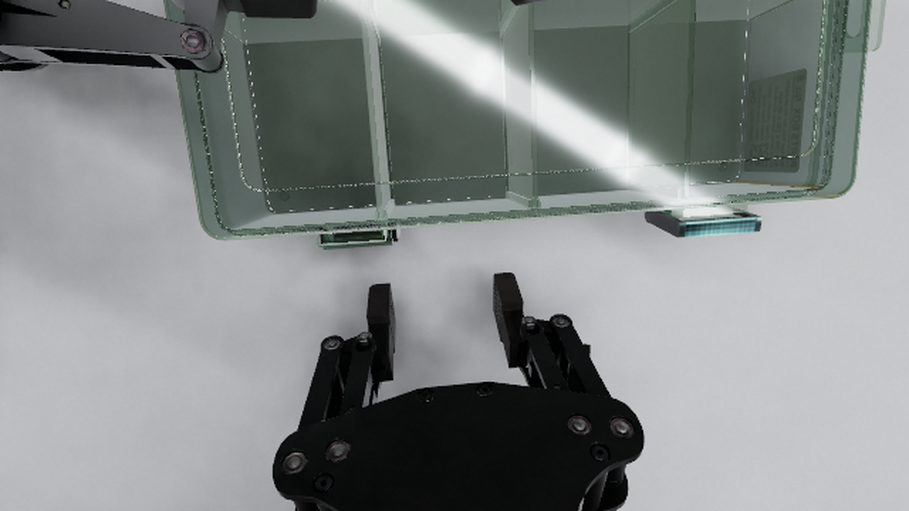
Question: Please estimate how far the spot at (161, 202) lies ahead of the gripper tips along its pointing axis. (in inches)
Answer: About 1.4 inches

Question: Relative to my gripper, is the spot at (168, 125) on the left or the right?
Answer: Left

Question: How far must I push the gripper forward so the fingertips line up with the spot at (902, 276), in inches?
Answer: About 0.5 inches

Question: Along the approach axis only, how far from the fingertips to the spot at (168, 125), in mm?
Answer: About 46 millimeters

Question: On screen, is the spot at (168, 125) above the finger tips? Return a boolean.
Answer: True

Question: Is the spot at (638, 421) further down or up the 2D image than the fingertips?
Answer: Down

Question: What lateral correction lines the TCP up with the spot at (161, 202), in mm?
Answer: Left 105 millimeters

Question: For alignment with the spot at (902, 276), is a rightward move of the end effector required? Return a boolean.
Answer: True

